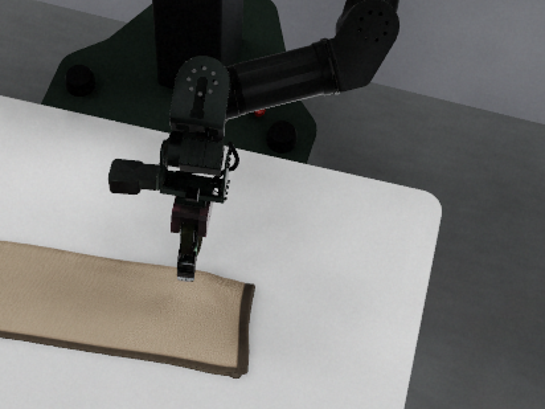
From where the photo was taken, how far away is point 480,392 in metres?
2.698

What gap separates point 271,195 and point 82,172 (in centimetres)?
32.4

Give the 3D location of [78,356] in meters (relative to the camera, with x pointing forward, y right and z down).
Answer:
(1.859, -0.304, 0.239)

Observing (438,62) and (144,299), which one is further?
(438,62)

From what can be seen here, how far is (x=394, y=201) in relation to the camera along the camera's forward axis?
2018mm

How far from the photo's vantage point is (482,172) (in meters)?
2.968

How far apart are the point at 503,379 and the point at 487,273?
0.265m

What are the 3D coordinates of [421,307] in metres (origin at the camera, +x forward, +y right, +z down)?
(1.925, 0.240, 0.167)

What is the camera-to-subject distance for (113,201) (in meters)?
1.995

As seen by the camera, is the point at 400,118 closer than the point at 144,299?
No

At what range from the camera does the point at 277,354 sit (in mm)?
1876

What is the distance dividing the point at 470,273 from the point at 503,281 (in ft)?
0.261

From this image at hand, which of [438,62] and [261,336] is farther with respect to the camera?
[438,62]

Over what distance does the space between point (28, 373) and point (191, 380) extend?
0.253m

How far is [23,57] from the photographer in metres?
3.067

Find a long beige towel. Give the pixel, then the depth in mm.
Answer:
(56, 317), 1886 mm

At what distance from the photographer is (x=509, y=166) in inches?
117.35

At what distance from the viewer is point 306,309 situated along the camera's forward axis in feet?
6.284
